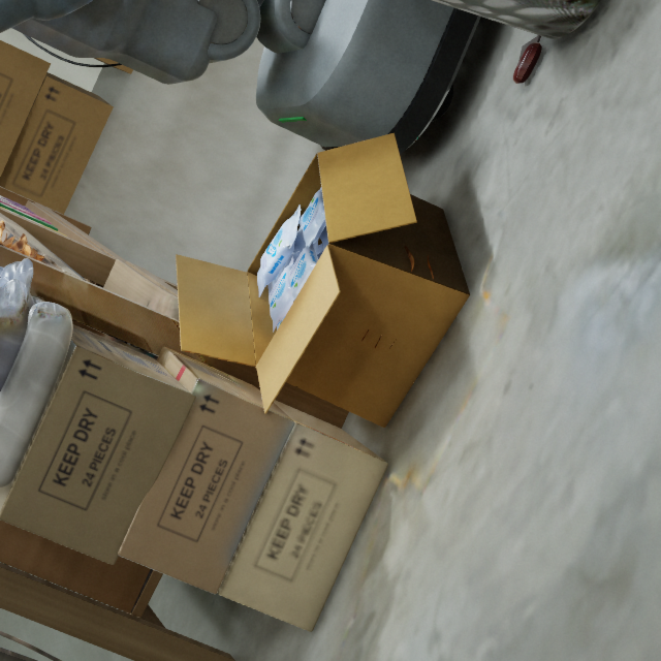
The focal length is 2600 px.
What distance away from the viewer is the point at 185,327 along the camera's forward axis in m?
4.270

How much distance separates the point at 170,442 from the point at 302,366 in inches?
10.69

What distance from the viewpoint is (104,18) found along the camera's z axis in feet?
14.788

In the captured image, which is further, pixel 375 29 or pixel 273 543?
pixel 375 29

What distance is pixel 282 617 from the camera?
4.191m

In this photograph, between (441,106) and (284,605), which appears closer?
(284,605)

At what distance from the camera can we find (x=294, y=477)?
13.654 ft

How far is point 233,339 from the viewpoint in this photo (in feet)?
14.065

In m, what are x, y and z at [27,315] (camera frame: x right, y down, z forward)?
(-0.469, -0.023, 4.024)

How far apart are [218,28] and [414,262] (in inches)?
27.09

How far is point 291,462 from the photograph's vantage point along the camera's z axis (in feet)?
13.638

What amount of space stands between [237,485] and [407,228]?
0.528m

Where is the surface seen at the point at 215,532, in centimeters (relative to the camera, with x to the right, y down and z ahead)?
(-18.3, 32.1, 413.8)

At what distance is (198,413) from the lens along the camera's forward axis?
4.103 metres

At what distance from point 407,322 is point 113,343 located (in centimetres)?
51.4

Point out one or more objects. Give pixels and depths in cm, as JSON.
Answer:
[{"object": "brown carton", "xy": [222, 443], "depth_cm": 411.9}, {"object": "open brown cardboard box", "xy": [336, 316], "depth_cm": 418.5}]

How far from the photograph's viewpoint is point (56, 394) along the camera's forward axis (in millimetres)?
4045
